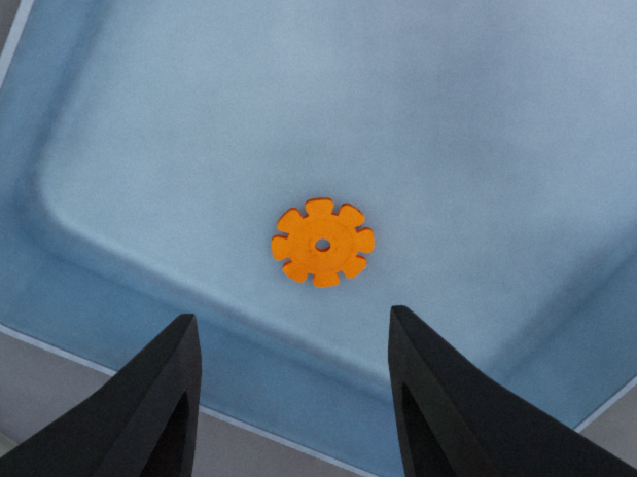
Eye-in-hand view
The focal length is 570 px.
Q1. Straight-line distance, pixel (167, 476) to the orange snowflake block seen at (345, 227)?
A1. About 9.7 centimetres

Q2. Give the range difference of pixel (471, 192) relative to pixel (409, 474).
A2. About 7.1 centimetres

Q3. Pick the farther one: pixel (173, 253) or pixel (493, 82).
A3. Pixel (173, 253)

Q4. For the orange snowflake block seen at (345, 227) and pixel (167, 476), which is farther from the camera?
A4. The orange snowflake block seen at (345, 227)

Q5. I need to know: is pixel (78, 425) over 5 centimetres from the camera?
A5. Yes

